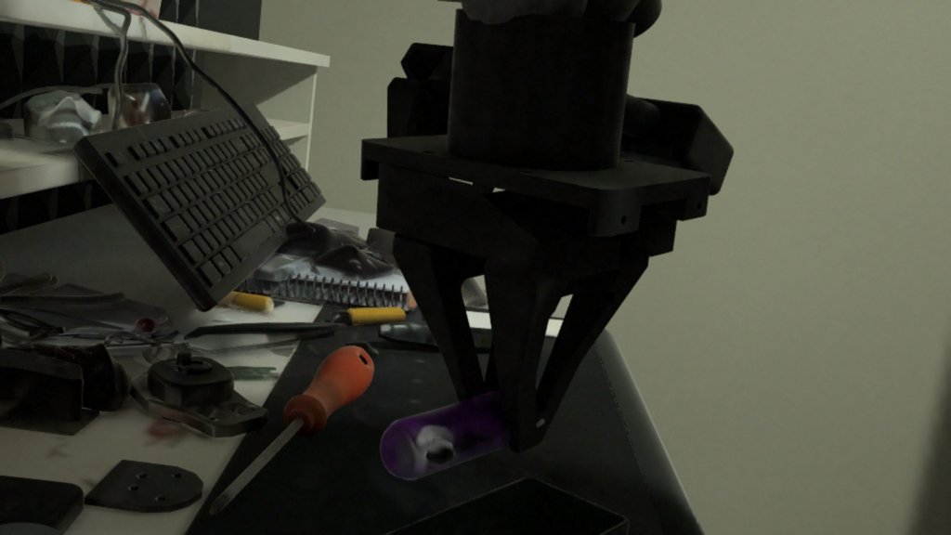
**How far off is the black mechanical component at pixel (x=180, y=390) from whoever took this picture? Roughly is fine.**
roughly 48 cm

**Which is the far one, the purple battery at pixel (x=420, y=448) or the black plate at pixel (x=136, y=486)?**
the black plate

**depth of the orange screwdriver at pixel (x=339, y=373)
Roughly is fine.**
roughly 52 cm

